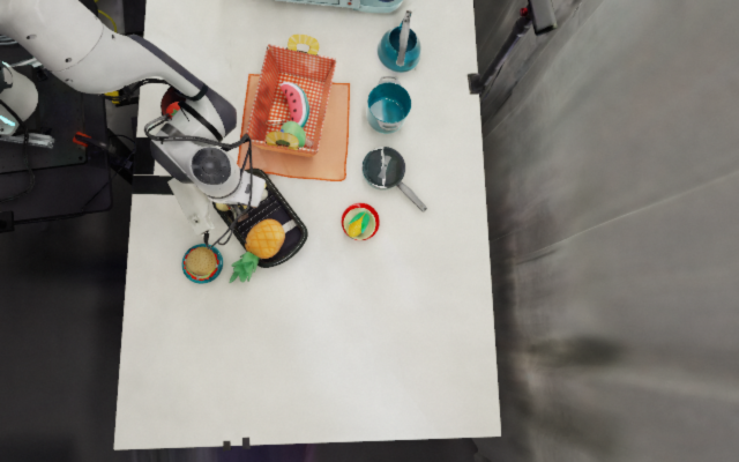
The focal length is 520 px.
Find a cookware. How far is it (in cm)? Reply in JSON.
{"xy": [386, 161], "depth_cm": 135.0}
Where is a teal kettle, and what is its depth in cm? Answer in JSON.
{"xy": [402, 58], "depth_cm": 136.5}
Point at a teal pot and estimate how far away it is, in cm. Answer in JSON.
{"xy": [392, 99], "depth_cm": 143.3}
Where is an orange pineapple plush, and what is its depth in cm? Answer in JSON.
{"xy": [256, 239], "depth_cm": 124.1}
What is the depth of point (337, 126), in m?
1.404
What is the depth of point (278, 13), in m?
1.455
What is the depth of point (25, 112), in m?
1.248
